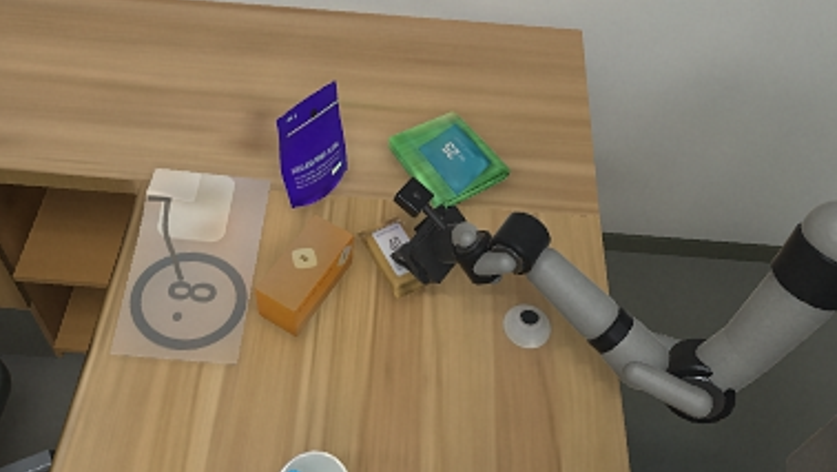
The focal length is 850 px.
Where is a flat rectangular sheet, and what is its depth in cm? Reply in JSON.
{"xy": [209, 280], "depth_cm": 128.3}
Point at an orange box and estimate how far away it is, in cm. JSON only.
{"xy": [313, 280], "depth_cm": 120.7}
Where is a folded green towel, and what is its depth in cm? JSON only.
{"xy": [406, 151], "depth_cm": 142.9}
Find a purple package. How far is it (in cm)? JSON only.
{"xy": [317, 173], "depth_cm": 136.4}
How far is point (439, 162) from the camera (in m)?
1.414
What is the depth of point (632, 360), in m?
1.060
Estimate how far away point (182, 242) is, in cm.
132.2
